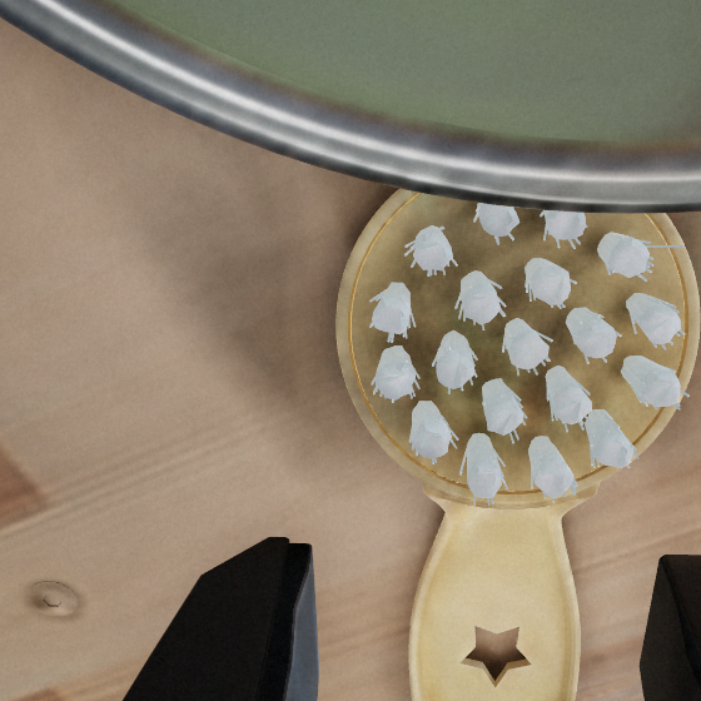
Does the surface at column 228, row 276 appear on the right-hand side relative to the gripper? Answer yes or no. no
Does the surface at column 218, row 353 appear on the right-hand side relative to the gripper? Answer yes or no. no
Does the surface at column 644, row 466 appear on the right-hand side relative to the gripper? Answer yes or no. yes
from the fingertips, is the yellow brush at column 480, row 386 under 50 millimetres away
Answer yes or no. yes
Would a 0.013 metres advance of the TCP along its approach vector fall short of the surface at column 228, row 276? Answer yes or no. yes
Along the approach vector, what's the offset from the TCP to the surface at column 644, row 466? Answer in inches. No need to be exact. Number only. 1
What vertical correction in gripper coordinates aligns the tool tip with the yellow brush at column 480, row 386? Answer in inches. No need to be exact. up: 1
